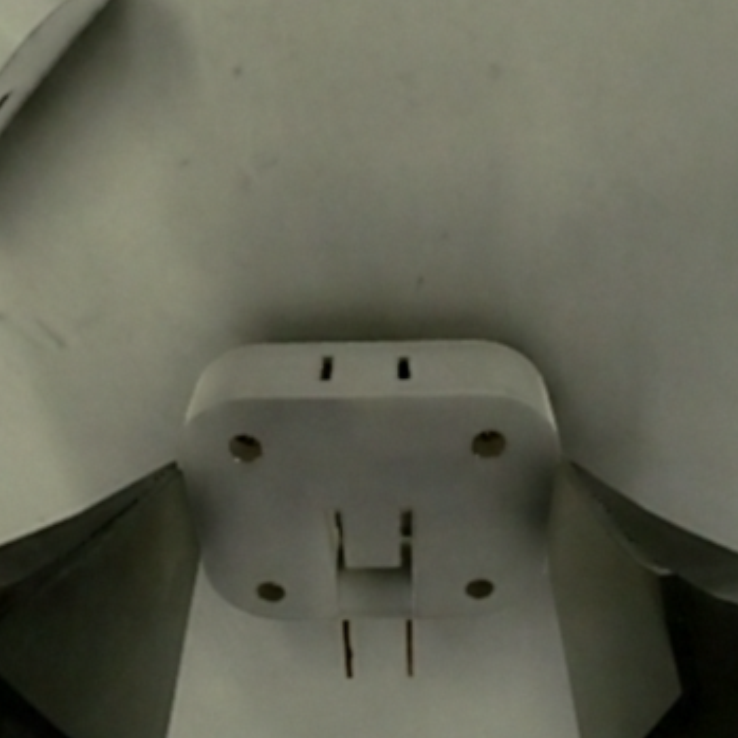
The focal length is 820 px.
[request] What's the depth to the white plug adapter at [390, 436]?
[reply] 13.1 cm.
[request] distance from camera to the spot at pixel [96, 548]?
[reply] 9.8 cm.
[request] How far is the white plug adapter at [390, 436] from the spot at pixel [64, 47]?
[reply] 8.3 cm.
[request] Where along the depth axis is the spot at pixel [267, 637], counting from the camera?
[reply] 19.9 cm.
